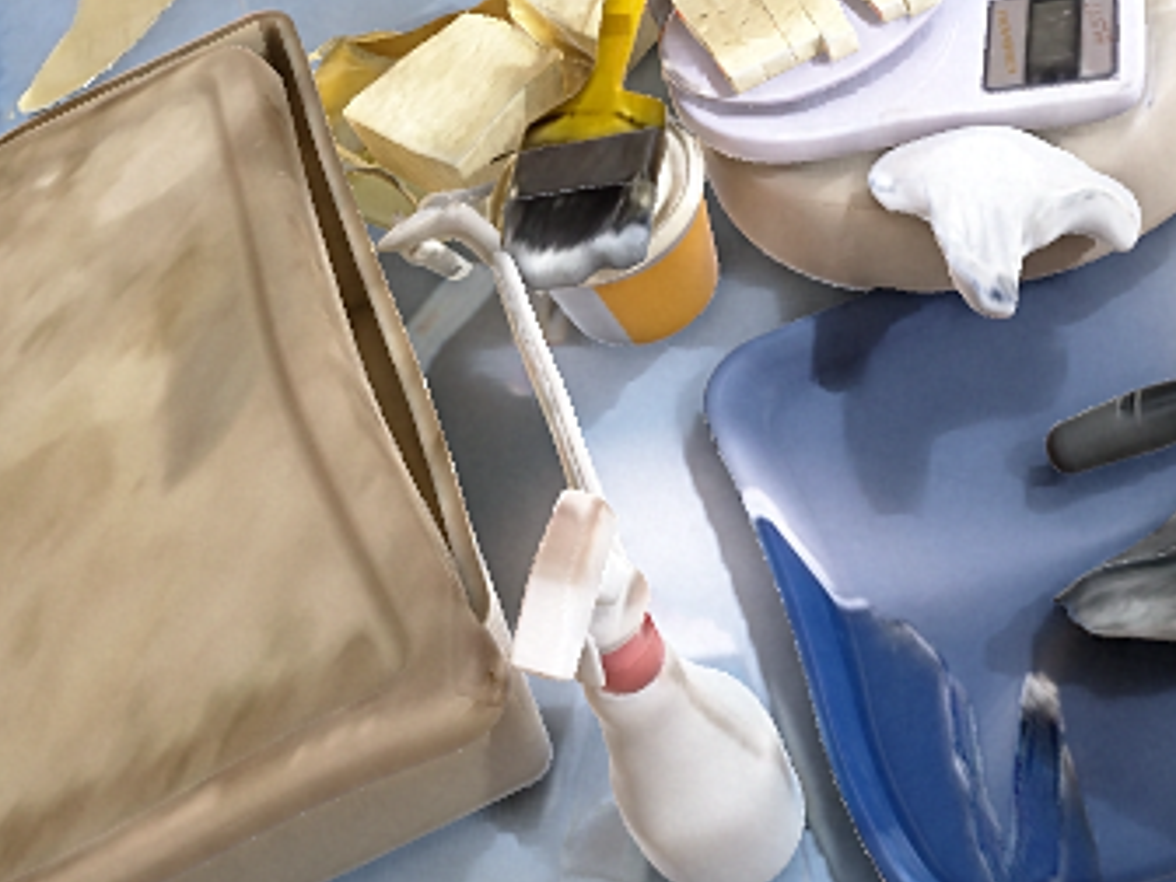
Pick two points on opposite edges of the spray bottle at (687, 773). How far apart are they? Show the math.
Actual size ≈ 6.7 cm
Endpoints: (619, 808), (776, 729)
Size in the image = √((776 - 619)² + (808 - 729)²) = 176 px
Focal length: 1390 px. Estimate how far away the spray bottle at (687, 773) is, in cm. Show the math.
Depth = focal length × actual size / size in the image = 1390 × 6.7 / 176 = 52.9 cm
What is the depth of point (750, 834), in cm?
52.7
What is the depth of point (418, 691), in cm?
45.1
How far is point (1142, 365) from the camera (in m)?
0.626
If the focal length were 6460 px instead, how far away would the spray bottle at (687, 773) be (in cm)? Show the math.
Depth = focal length × actual size / size in the image = 6460 × 6.7 / 176 = 245.9 cm
